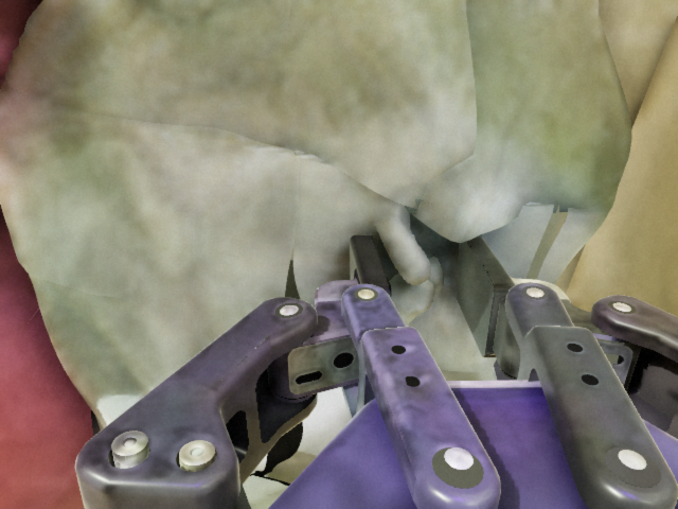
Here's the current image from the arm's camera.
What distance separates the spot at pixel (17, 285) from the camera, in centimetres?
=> Approximately 20.6 cm
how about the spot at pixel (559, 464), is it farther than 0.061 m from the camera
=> Yes
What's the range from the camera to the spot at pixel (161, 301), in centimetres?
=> Approximately 17.6 cm
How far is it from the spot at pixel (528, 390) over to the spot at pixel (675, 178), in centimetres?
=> Approximately 14.3 cm
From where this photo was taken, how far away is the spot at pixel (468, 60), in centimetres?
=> Approximately 14.5 cm
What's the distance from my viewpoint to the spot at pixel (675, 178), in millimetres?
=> Approximately 196 mm
